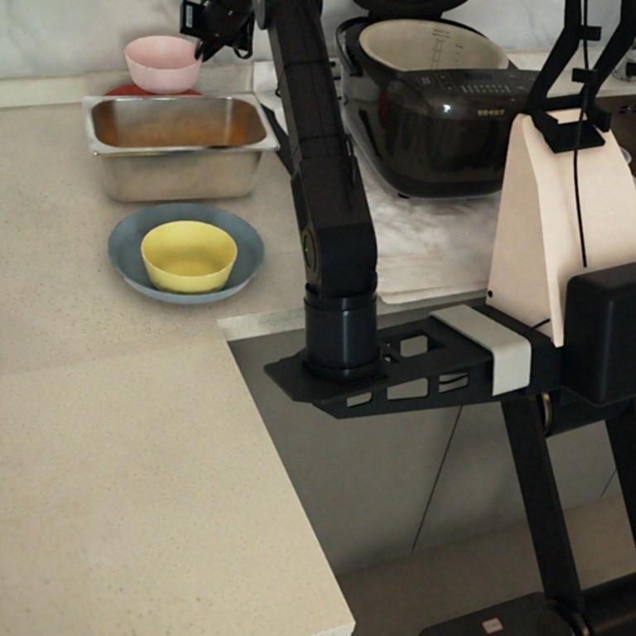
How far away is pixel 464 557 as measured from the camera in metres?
1.84

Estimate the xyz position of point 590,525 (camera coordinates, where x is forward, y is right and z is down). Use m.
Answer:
(1.947, 0.615, 0.469)

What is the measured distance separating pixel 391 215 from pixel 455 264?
13.2cm

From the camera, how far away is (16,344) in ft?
3.23

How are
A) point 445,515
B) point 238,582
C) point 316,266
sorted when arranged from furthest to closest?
point 445,515, point 316,266, point 238,582

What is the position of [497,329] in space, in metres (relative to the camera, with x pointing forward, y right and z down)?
(1.016, 0.212, 0.013)

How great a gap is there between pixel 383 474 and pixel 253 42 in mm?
779

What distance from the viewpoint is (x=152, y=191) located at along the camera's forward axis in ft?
3.99

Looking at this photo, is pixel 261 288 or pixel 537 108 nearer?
pixel 537 108

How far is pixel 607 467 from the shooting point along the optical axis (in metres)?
1.79

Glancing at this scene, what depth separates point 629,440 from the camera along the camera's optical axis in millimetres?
1152

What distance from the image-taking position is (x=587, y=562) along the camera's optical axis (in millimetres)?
1869

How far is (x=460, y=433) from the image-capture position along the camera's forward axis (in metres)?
1.49

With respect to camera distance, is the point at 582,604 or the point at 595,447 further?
the point at 595,447

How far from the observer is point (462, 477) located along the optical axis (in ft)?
5.21

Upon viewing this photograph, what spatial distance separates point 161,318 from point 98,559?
341mm

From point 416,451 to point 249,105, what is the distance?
636 millimetres
